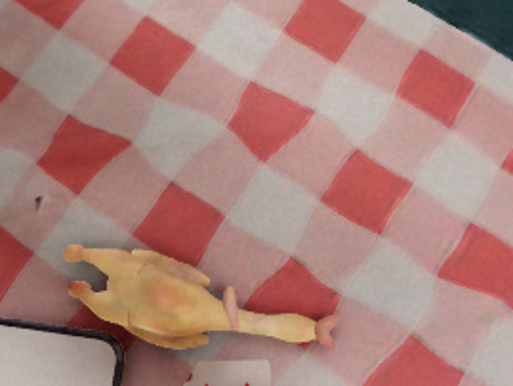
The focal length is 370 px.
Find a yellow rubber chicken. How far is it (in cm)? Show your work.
Pixel: (134, 295)
Endpoints: (181, 349), (206, 277)
Apparent span = sqrt((206 - 181)**2 + (349 - 277)**2) = 76 px
Actual span ~ 4.0 cm
Distance = focal length * actual span / apparent span = 370 * 4.0 / 76 = 19.5 cm
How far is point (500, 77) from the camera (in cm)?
23.6
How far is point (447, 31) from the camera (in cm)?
24.1
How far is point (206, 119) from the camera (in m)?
0.233
